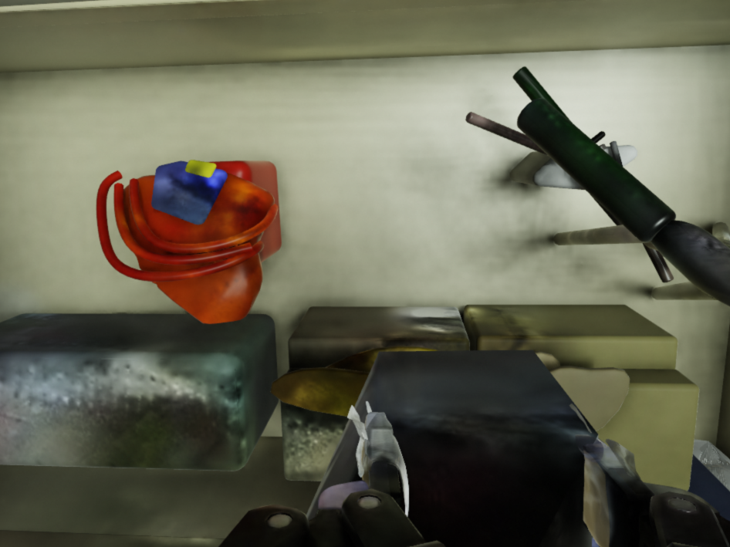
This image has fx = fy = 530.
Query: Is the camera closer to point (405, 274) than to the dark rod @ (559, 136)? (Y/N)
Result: N
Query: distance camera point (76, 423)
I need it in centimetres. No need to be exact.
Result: It's 36 cm away.
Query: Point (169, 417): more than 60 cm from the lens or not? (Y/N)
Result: N
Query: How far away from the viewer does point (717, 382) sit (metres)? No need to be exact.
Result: About 0.43 m.
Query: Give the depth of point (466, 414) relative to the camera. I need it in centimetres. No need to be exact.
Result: Close to 16 cm.
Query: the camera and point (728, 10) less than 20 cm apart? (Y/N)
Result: N
